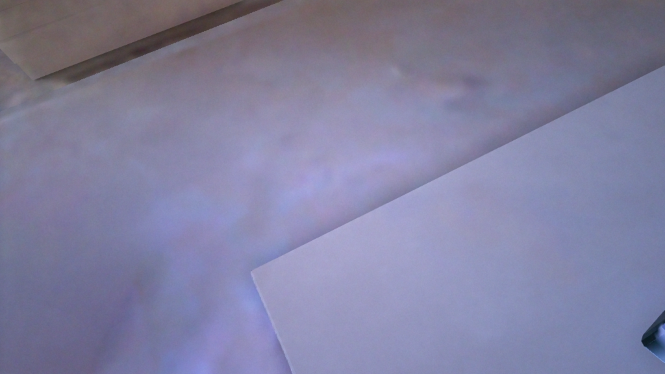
Depth to pixel x=24, y=10, please.
[a] 358 millimetres
[b] 181 millimetres
[c] 709 millimetres
Answer: [b]
Depth to pixel x=221, y=4, please.
[a] 206 millimetres
[b] 431 millimetres
Answer: [a]
Depth to pixel x=481, y=182, please.
[a] 141 millimetres
[b] 442 millimetres
[c] 249 millimetres
Answer: [a]
Depth to pixel x=378, y=303, please.
[a] 84 millimetres
[b] 129 millimetres
Answer: [b]
Depth to pixel x=435, y=336, please.
[a] 124 millimetres
[b] 264 millimetres
[c] 562 millimetres
[d] 58 millimetres
Answer: [a]
